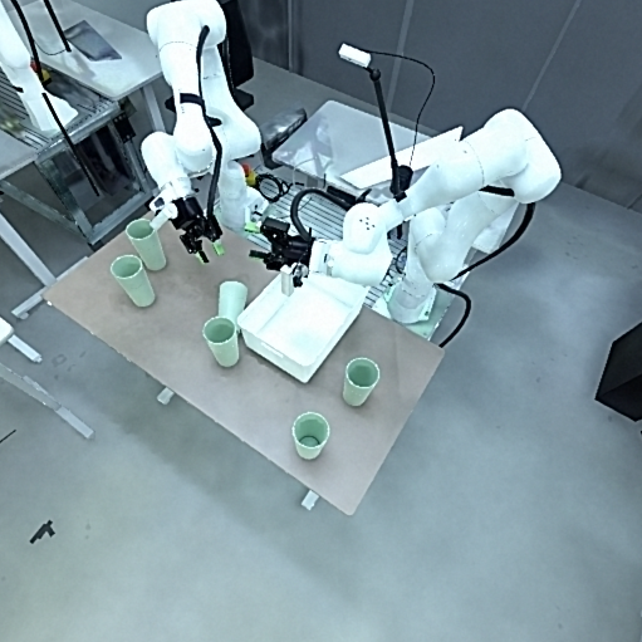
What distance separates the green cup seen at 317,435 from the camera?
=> Approximately 103.0 cm
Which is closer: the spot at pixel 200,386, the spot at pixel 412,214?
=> The spot at pixel 412,214
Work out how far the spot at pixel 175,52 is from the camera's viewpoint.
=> Approximately 104.0 cm
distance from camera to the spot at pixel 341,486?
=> Approximately 98.9 cm
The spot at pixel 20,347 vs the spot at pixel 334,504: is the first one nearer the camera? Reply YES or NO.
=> NO
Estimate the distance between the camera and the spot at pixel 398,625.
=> Approximately 153.8 cm
